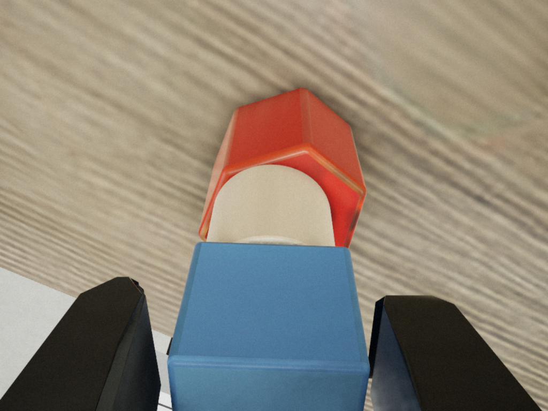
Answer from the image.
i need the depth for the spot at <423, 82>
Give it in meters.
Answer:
about 0.159 m
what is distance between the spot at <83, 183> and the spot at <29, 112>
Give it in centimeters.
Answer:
about 2.7 cm
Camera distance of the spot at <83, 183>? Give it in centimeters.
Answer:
about 17.9 cm
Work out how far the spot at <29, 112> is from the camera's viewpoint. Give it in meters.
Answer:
about 0.166 m
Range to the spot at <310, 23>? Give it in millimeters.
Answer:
about 151 mm
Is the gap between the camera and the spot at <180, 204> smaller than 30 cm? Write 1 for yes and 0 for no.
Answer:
1
